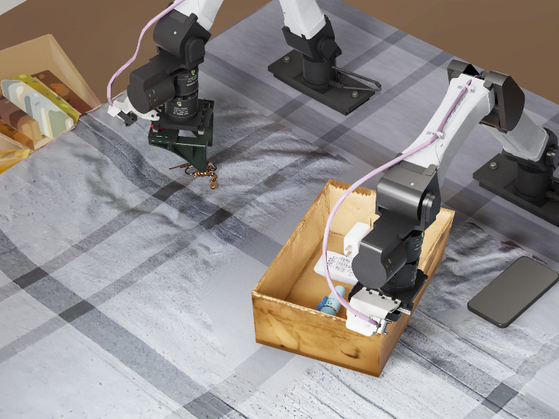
Checking the snack pack seen at x=57, y=86 against pixel x=459, y=123, the one with less depth is pixel x=459, y=123.
Looking through the camera, the black smartphone seen at x=520, y=291 is about 2.53 m away.
Along the camera's viewing axis, pixel x=78, y=116 is 3.23 m out.
